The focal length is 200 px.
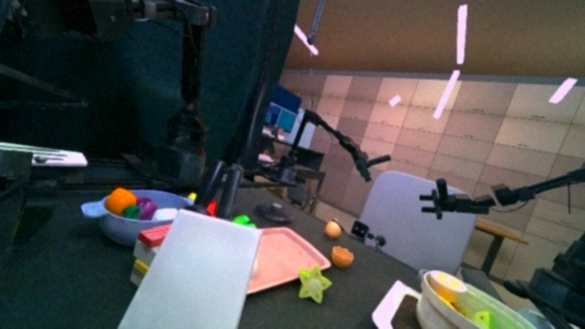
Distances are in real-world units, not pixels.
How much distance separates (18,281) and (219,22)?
31.71 inches

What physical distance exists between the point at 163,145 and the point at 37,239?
1.015 feet

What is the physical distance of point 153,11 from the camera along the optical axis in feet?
0.946

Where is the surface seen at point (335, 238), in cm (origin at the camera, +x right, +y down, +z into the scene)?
(11.7, 20.3, 54.5)

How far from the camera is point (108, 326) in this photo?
0.186 metres

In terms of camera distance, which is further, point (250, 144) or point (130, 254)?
point (250, 144)

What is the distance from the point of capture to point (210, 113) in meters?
0.785

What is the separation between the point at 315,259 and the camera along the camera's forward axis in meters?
0.399

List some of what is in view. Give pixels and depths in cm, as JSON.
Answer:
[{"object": "black handled utensil", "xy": [213, 177], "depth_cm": 18.3}]

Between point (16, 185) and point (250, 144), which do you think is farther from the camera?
point (250, 144)

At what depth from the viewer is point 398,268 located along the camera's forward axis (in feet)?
1.578

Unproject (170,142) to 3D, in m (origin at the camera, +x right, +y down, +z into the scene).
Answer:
(-0.346, -0.064, 0.562)

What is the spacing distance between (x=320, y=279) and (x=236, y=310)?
189mm

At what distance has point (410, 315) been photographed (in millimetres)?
272

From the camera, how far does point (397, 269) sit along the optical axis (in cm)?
47.3

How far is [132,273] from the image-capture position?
9.24 inches

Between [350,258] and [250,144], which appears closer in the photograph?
[350,258]

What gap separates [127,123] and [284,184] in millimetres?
628
